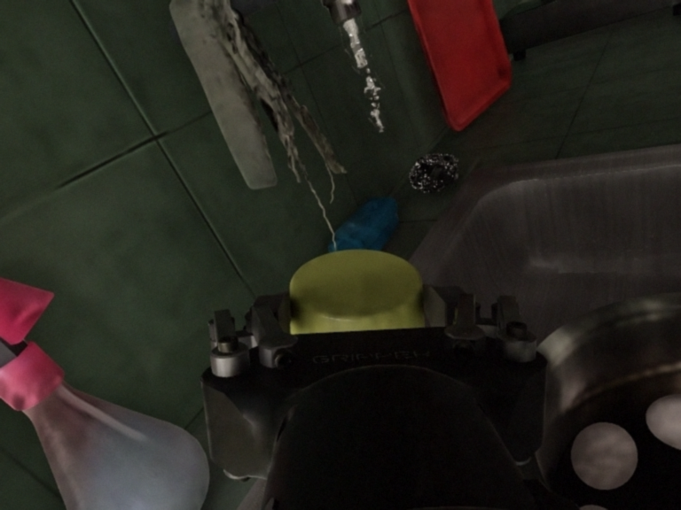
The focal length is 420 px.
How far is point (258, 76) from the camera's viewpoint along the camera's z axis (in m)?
0.32

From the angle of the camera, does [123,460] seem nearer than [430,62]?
Yes

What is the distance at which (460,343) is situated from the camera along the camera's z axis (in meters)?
0.11

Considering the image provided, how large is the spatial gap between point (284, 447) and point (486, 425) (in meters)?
0.04

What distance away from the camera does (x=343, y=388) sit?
80 mm

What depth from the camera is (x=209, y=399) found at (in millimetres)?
108

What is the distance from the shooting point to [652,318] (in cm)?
31.5

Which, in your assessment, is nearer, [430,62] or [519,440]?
[519,440]

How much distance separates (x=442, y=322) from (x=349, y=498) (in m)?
0.13

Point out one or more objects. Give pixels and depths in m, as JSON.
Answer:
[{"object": "spray bottle", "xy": [135, 463], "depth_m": 0.255}, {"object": "red tray", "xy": [467, 88], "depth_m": 0.763}, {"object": "grey rag", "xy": [233, 102], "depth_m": 0.328}, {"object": "egg", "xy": [606, 457], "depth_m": 0.312}]

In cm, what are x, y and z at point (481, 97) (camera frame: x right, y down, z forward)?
(26.3, -29.5, 78.8)

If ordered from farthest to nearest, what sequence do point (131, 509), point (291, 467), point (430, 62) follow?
point (430, 62)
point (131, 509)
point (291, 467)

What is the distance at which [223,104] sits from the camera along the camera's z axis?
329 millimetres

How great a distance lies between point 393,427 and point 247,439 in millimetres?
50

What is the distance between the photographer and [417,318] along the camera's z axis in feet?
0.65

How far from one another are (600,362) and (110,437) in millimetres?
355

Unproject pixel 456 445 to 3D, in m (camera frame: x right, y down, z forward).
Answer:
(0.017, 0.028, 0.062)

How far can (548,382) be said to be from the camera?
31.1 cm
